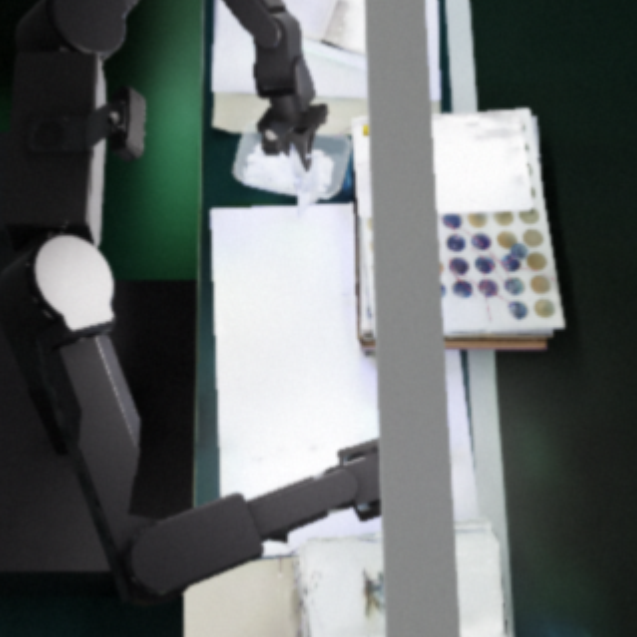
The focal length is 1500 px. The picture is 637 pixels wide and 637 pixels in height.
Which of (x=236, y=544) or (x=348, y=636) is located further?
(x=348, y=636)

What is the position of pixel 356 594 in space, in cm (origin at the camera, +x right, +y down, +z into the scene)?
(5.4, 39.6, 218.7)

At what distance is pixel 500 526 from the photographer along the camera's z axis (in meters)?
2.34

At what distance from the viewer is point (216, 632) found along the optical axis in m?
2.26

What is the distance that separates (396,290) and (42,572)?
145.6 cm

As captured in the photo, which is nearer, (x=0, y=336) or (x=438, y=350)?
(x=438, y=350)

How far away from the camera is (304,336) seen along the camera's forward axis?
96.83 inches

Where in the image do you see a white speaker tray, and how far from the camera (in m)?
(524, 230), 2.429 m

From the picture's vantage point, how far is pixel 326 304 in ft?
8.15

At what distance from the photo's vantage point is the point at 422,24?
172.5 cm

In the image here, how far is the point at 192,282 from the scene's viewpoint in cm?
305.8

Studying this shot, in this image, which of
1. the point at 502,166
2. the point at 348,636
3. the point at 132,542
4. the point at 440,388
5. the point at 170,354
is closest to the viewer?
the point at 440,388

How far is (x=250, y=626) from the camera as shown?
89.20 inches

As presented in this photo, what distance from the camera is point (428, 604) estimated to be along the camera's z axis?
1.46 meters

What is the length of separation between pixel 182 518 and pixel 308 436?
0.58 metres

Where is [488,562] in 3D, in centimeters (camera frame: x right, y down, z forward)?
(24.3, 35.0, 220.1)

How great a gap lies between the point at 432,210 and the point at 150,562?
0.55 m

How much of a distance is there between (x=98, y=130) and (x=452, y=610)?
0.80 meters
